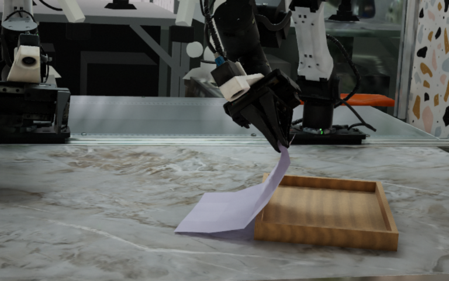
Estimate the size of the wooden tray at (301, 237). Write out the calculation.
Physical size ≈ 18.2 cm
Edge pixels: (260, 230), (398, 241)
Apparent size = sqrt((398 - 260)^2 + (241 - 230)^2) = 138 px
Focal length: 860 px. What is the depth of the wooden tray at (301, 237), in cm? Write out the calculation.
Distance = focal length * physical size / apparent size = 860 * 18.2 / 138 = 113.4 cm
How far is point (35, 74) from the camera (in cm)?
134.5
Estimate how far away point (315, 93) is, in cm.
173.9
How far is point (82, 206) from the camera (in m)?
1.258
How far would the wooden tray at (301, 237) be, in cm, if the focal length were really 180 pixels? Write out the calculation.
Distance = focal length * physical size / apparent size = 180 * 18.2 / 138 = 23.7 cm
